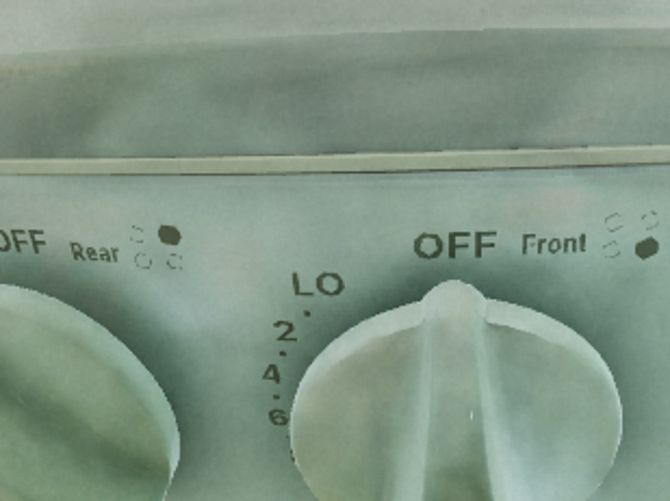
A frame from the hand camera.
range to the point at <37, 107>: 96 mm
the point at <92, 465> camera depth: 106 mm
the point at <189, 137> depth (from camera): 96 mm
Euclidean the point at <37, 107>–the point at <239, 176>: 33 mm
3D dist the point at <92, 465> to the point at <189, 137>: 55 mm
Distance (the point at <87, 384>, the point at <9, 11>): 57 mm
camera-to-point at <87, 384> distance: 103 mm
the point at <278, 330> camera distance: 110 mm
